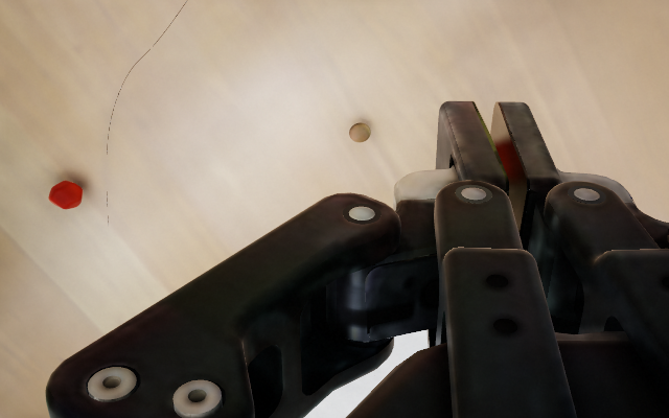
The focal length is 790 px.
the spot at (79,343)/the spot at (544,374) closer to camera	The spot at (544,374).
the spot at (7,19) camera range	0.193 metres.
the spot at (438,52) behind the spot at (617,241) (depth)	0.085 metres.
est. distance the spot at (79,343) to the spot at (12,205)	0.051 metres.
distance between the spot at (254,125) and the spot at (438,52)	0.051 metres.
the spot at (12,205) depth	0.220 metres.
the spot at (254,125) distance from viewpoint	0.208 metres.
